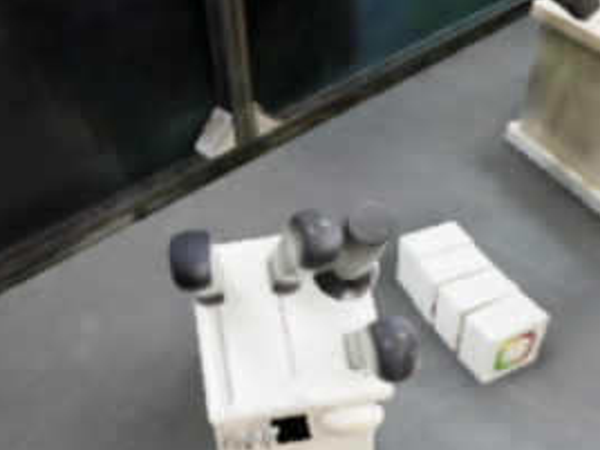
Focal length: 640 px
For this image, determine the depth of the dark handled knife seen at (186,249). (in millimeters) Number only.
188
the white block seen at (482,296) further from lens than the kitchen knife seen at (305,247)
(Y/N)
Y
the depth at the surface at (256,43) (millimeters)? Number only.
519
